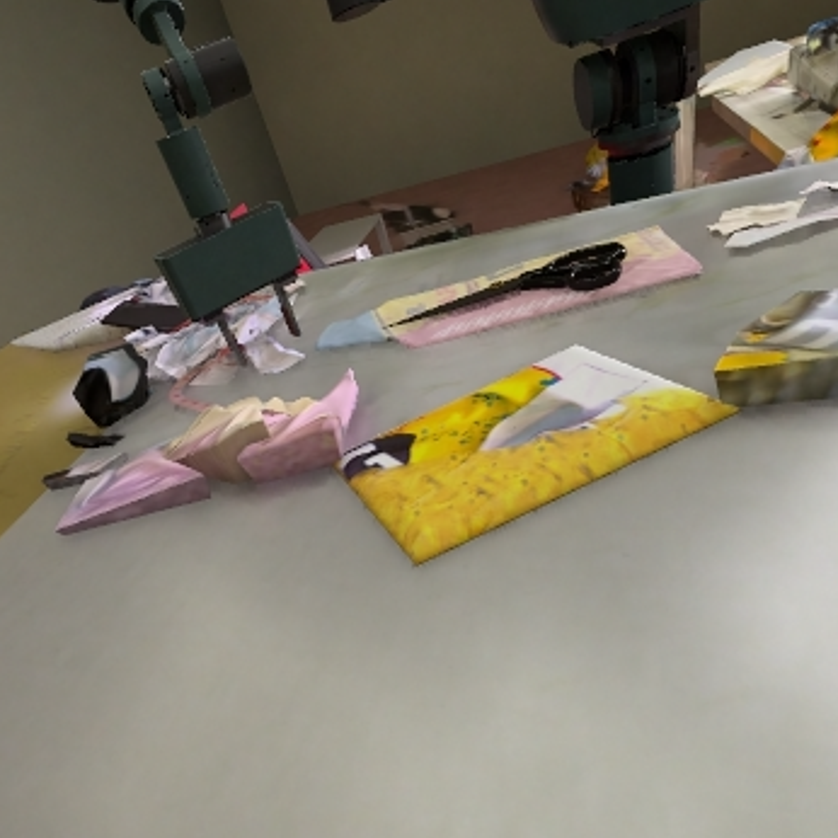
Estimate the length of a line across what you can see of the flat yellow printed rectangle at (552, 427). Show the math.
True size ≈ 25.2 cm
Edges: (371, 513), (658, 377)
Size in pixels = √((658 − 371)² + (513 − 377)²) = 318 px
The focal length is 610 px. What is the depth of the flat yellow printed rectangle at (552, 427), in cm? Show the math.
Depth = focal length × true size / size in pixels = 610 × 25.2 / 318 = 48.3 cm
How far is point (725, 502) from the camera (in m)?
0.380
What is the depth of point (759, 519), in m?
0.362
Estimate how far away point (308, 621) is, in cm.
41.2
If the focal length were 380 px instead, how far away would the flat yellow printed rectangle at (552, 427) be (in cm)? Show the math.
Depth = focal length × true size / size in pixels = 380 × 25.2 / 318 = 30.1 cm
